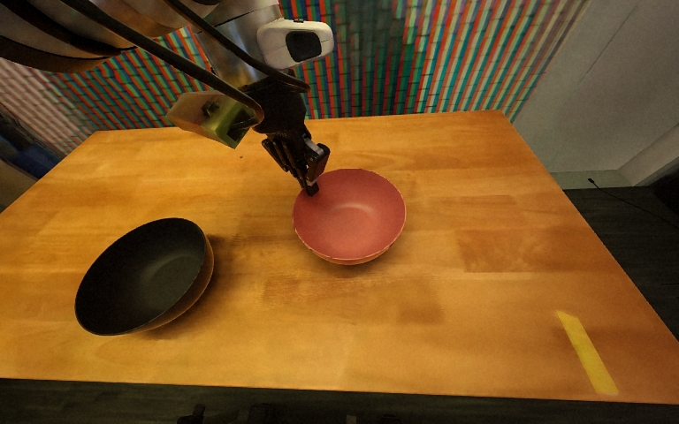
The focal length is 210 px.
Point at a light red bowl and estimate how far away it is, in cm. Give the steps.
Location: (350, 234)
Edges: (312, 251), (385, 178)
Span in pixels = sqrt((385 - 312)**2 + (251 - 178)**2) = 103 px
Real span ~ 16.8 cm
Depth = focal length * real span / span in pixels = 210 * 16.8 / 103 = 34.3 cm
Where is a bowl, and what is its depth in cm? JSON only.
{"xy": [140, 290], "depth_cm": 34.8}
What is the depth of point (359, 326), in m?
0.301
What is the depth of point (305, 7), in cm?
60.0
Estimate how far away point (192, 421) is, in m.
0.287
